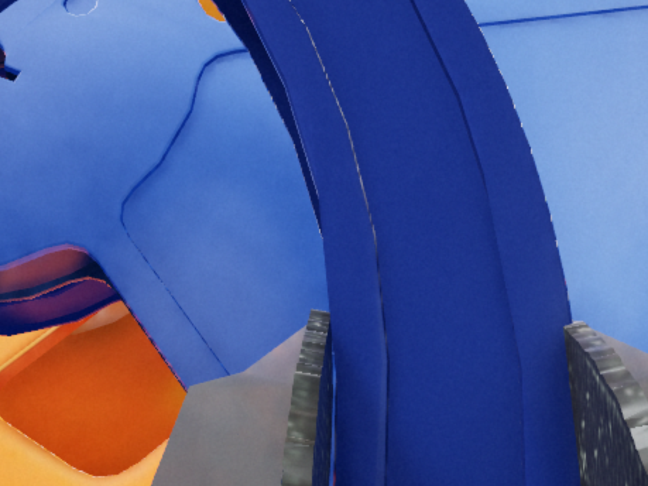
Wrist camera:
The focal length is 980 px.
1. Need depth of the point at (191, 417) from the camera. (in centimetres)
Around 9.4 centimetres.
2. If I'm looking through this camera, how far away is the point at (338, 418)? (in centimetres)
Around 11.8 centimetres.
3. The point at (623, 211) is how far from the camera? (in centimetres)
Around 19.7 centimetres.
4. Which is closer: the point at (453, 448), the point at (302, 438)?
The point at (302, 438).
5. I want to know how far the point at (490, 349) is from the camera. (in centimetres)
Around 12.2 centimetres.
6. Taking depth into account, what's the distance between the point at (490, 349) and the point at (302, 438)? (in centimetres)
Around 4.0 centimetres.
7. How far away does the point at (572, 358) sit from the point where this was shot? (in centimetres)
Around 11.6 centimetres.
